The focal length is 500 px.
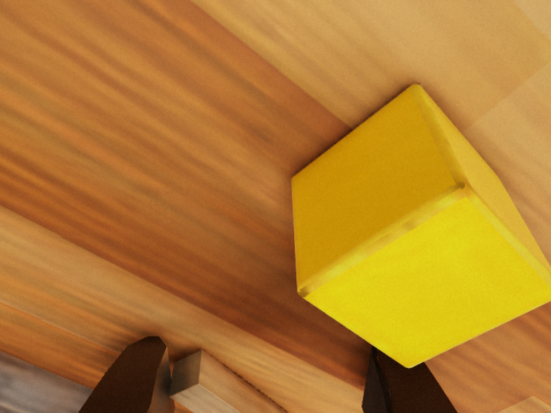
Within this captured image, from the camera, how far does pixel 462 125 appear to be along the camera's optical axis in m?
0.09

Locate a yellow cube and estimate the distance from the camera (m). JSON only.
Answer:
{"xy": [377, 251], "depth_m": 0.069}

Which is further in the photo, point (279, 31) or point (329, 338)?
point (329, 338)

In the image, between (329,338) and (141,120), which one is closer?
(141,120)

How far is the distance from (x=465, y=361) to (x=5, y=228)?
0.12 m

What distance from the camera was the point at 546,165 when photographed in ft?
0.32

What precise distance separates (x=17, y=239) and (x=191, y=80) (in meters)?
0.06

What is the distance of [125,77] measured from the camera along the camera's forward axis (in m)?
0.09

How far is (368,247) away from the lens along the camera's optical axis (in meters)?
0.07

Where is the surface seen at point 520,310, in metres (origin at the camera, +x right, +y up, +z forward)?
(0.037, -0.016, 0.077)

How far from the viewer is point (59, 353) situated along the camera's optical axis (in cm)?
13.3

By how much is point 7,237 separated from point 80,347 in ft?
0.13

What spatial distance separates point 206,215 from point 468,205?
0.06 m

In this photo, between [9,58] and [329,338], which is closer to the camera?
[9,58]

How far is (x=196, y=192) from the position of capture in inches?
3.95

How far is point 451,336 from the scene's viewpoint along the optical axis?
0.08 meters

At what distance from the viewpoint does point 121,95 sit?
8.7 centimetres

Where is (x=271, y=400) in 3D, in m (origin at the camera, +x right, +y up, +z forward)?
(-0.001, -0.057, 0.149)
